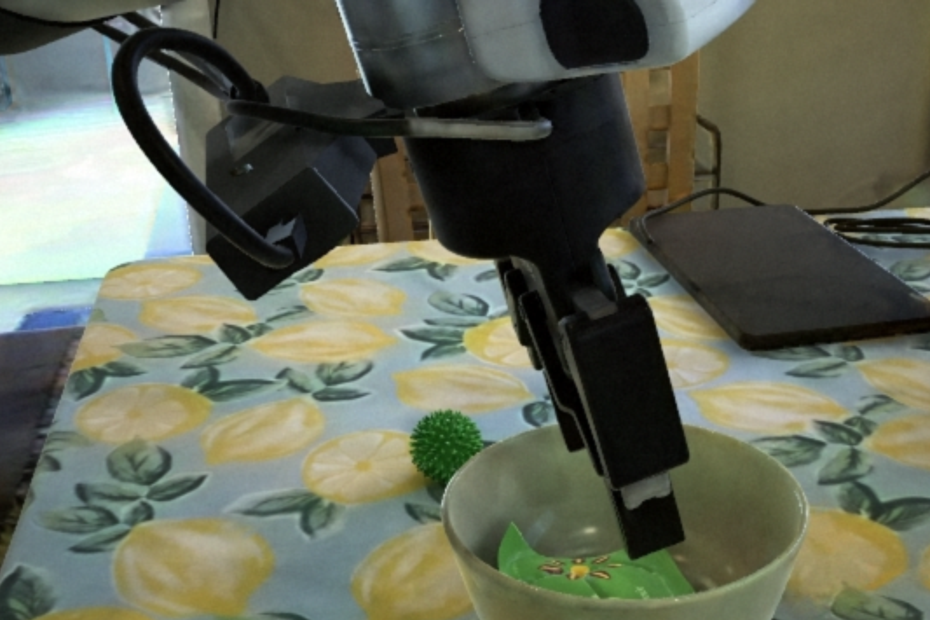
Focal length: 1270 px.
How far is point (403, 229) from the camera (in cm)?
133.7
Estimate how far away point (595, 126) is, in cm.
39.6
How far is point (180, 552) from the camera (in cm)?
59.2
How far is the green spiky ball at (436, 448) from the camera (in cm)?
66.2
